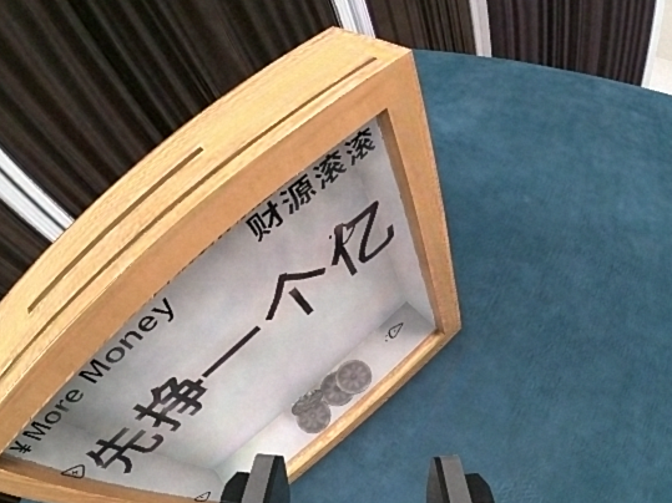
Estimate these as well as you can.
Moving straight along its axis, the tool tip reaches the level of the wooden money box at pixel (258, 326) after 6.9 cm.
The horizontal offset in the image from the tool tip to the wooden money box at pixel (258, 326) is 4.0 cm to the left.
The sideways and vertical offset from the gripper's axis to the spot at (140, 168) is 7.4 cm to the left and 7.8 cm up.
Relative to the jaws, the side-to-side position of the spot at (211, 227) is 4.1 cm to the left.
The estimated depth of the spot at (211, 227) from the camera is 11.3 cm.
